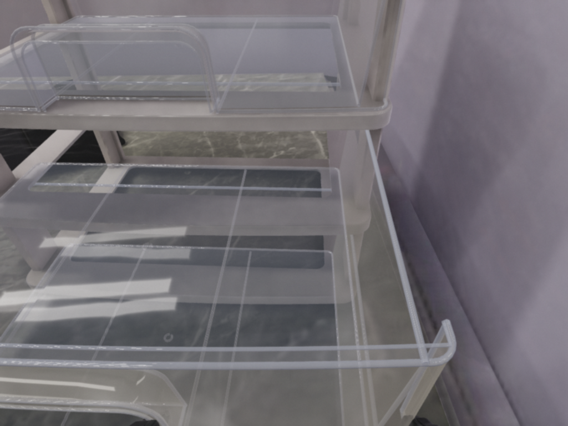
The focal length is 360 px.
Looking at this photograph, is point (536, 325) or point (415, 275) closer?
point (536, 325)

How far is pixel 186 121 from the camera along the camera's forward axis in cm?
15.9

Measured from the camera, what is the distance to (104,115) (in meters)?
0.16

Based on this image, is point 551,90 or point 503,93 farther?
point 503,93

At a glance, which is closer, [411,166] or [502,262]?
[502,262]

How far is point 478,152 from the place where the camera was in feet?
0.87

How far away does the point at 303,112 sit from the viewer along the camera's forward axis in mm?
158

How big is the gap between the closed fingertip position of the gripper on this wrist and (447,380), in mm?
181

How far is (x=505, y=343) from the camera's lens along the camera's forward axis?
0.810ft

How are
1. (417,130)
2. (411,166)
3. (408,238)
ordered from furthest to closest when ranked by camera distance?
(411,166) > (417,130) > (408,238)

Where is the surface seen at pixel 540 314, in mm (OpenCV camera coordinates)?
(150, 59, 211)

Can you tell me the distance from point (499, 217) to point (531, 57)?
100mm

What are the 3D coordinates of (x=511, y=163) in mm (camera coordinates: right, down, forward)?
(145, -32, 230)

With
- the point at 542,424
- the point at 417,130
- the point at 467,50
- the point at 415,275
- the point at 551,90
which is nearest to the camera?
the point at 551,90

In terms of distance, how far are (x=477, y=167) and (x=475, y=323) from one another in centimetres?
12.3

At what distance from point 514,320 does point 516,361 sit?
2.7cm

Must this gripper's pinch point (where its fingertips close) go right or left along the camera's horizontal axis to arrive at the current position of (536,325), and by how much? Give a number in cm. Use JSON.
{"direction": "right", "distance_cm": 14.9}

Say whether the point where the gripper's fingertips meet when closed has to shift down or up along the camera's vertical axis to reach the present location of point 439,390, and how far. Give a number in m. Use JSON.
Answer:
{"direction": "down", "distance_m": 0.051}

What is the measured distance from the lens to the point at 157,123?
16.0cm

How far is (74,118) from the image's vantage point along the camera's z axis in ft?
0.53

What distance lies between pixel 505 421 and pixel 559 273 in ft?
0.34

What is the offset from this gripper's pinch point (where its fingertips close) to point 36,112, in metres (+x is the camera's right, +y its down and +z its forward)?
(-0.112, -0.103, 0.049)

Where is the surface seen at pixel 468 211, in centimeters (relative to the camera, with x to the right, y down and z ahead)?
(14.6, -0.1, 28.6)

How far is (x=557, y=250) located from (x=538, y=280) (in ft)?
0.08

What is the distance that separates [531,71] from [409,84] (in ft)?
0.62

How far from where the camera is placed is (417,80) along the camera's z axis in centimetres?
36.6

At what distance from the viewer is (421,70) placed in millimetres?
354
